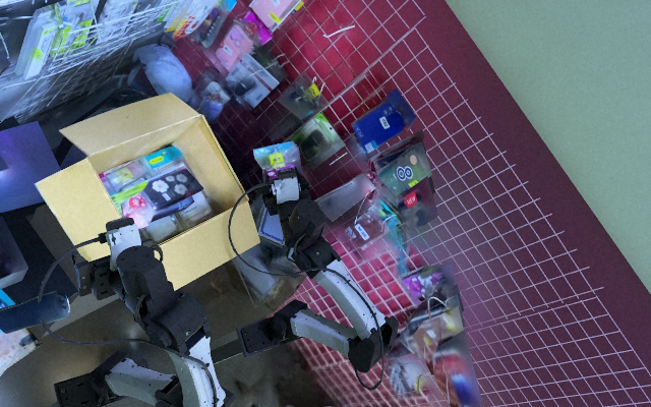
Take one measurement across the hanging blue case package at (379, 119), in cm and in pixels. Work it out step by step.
Actual size ≈ 9.7 cm
Opposite edges: (371, 107), (393, 139)
Size in pixels = √((393 − 371)² + (139 − 107)²) = 39 px
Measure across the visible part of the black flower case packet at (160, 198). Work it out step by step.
Actual size ≈ 7.9 cm
Opposite edges: (149, 181), (167, 208)
Size in pixels = √((167 − 149)² + (208 − 181)²) = 32 px
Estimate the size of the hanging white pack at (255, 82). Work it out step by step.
Actual size ≈ 12.2 cm
Opposite edges: (236, 64), (267, 94)
Size in pixels = √((267 − 236)² + (94 − 64)²) = 43 px
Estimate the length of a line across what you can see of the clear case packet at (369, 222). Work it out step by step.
Actual size ≈ 8.4 cm
Opposite edges: (362, 214), (381, 237)
Size in pixels = √((381 − 362)² + (237 − 214)²) = 30 px
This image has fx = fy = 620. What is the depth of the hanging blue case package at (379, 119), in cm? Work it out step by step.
Depth = focal length × actual size ÷ size in pixels = 620 × 9.7 ÷ 39 = 154.2 cm
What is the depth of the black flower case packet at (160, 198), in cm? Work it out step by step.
Depth = focal length × actual size ÷ size in pixels = 620 × 7.9 ÷ 32 = 153.1 cm
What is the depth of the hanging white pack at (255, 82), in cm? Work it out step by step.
Depth = focal length × actual size ÷ size in pixels = 620 × 12.2 ÷ 43 = 175.9 cm
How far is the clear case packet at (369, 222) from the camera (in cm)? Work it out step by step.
Depth = focal length × actual size ÷ size in pixels = 620 × 8.4 ÷ 30 = 173.6 cm
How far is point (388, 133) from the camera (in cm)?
156.3
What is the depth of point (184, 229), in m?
1.57
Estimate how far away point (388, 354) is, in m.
2.12
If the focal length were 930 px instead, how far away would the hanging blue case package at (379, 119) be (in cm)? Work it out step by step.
Depth = focal length × actual size ÷ size in pixels = 930 × 9.7 ÷ 39 = 231.3 cm
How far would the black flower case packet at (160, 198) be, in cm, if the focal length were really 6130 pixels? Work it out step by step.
Depth = focal length × actual size ÷ size in pixels = 6130 × 7.9 ÷ 32 = 1513.3 cm
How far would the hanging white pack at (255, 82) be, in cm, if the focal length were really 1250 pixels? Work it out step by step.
Depth = focal length × actual size ÷ size in pixels = 1250 × 12.2 ÷ 43 = 354.7 cm
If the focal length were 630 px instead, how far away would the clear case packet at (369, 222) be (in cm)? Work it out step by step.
Depth = focal length × actual size ÷ size in pixels = 630 × 8.4 ÷ 30 = 176.4 cm
